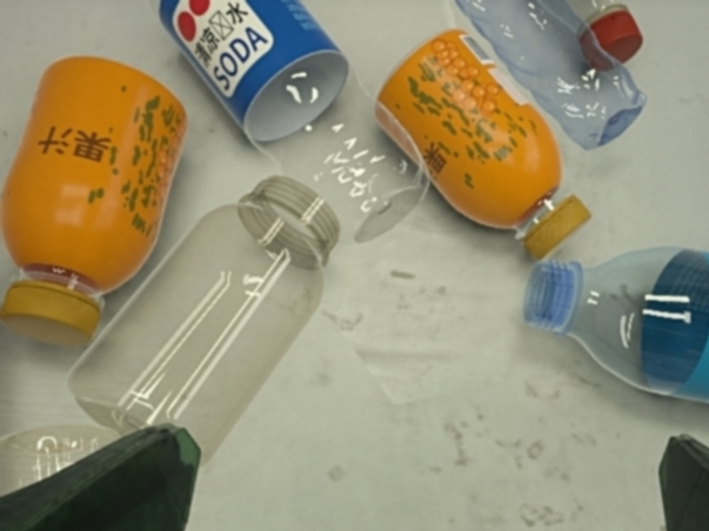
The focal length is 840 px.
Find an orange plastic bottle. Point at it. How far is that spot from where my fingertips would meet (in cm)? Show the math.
Where the fingertips would meet: at (412, 409), depth ≈ 14.3 cm
Orange plastic bottle: at (94, 223), depth ≈ 34.2 cm
Forward = object depth - fingertip depth = 34.2 - 14.3 = 19.9 cm
Right of the fingertips ≈ -13.8 cm
Down from the fingertips ≈ -5.9 cm
Straight-line distance = sqrt(forward^2 + right^2 + down^2) = sqrt(19.9^2 + (-13.8)^2 + (-5.9)^2) = 24.9 cm
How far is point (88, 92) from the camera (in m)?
0.35
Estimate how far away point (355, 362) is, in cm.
41.2
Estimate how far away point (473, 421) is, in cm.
41.7
